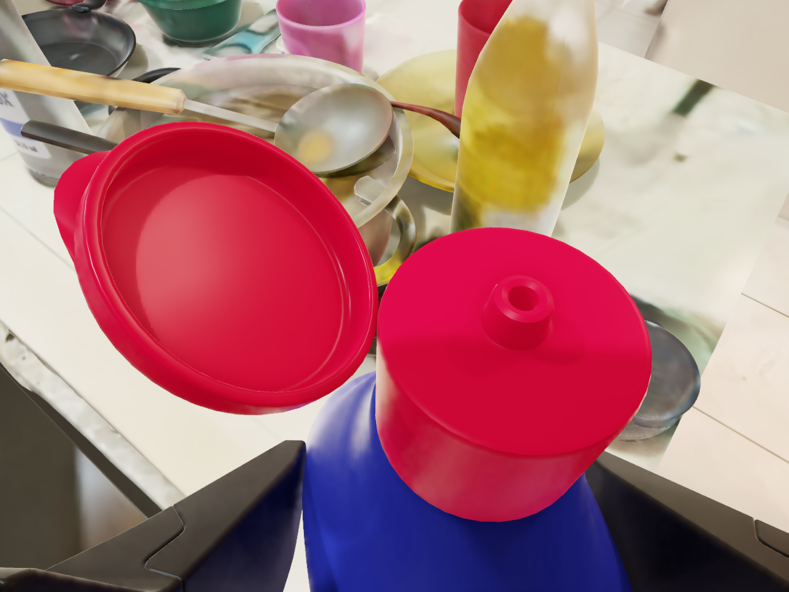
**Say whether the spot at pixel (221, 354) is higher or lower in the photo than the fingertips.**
higher

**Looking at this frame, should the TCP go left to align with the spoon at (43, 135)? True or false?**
true

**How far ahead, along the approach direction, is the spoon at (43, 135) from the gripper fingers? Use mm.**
278 mm

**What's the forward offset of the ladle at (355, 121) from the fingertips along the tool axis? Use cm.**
33.4 cm

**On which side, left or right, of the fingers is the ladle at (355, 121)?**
left

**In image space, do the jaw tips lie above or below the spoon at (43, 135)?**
below

